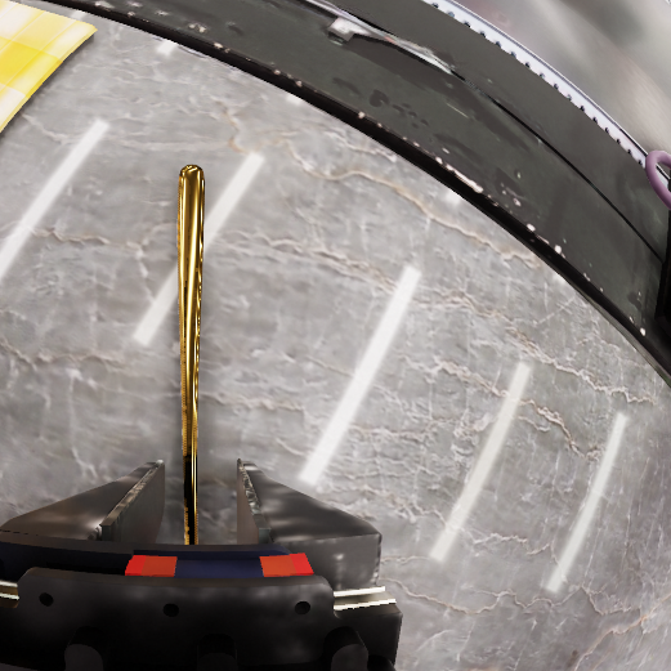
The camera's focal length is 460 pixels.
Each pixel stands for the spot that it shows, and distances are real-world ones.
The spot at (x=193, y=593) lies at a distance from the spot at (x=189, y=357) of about 10.5 cm.
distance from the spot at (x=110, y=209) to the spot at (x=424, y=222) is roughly 13.2 cm
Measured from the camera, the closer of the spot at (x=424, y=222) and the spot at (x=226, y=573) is the spot at (x=226, y=573).
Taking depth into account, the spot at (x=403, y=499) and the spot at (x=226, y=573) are 12.0 cm apart.
